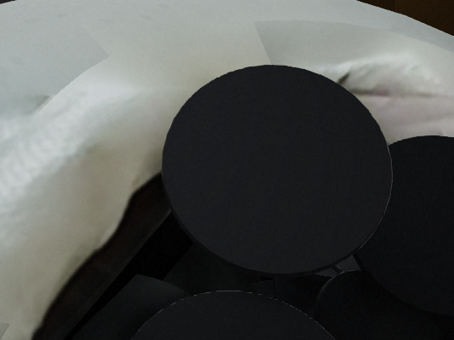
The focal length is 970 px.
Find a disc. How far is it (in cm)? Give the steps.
Position in the image: (295, 212)
Edge pixels: (162, 171), (391, 171)
Size in the image = 391 - 162 = 229 px
Actual size ≈ 7.5 cm
Distance = focal length × actual size / size in the image = 970 × 7.5 / 229 = 31.8 cm
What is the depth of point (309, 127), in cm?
32.3
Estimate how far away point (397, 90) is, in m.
0.42
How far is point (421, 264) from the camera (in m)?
0.35
